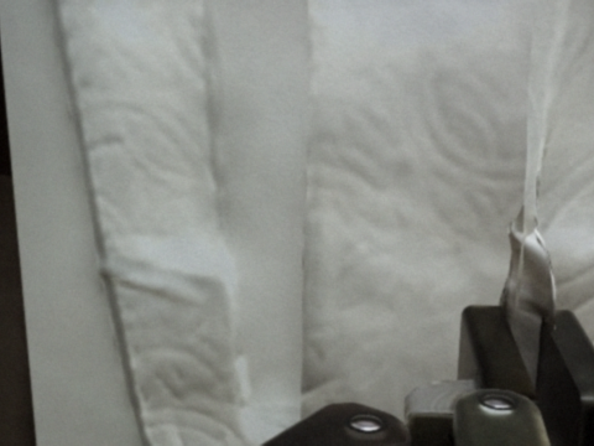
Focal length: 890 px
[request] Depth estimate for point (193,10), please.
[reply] 26.3 centimeters
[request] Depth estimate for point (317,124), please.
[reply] 26.5 centimeters
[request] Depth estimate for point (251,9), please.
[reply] 26.0 centimeters
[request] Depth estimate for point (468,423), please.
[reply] 11.4 centimeters
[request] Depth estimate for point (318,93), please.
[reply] 26.3 centimeters
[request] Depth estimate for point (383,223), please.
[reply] 27.0 centimeters
